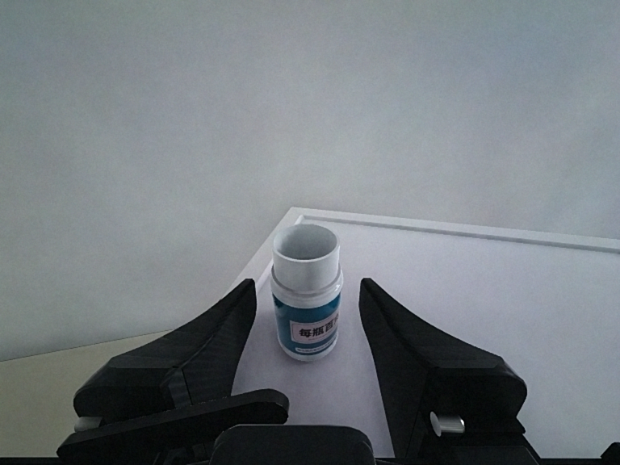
**Question:** tool tip to the spot at (x=67, y=173), distance please
**Answer:** 306 mm.

**Question:** I need to center on the spot at (x=202, y=23). Shift left or right?
**Answer:** Left.

**Question:** Where is the spot at (x=202, y=23) vertically relative to where my hand is pointing, in the wrist camera image?
**Answer:** Up: 189 mm.

**Question:** By how much should the gripper move forward to bring its tips level with the spot at (x=127, y=27)?
**Answer:** 138 mm.

**Question:** How far up or down in the gripper frame must the TCP shift to be aligned with the spot at (x=127, y=27)?
**Answer:** Up: 180 mm.

